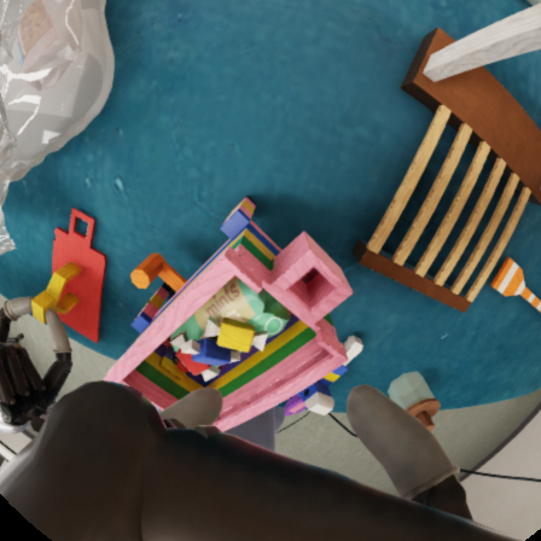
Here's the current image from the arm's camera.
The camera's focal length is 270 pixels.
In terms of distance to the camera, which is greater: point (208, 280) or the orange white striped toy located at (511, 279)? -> the orange white striped toy located at (511, 279)
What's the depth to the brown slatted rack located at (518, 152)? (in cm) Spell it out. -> fifteen centimetres
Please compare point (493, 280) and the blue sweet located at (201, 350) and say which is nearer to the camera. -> the blue sweet located at (201, 350)
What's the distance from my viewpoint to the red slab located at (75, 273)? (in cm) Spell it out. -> twenty-two centimetres
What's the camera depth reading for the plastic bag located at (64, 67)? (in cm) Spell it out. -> eleven centimetres
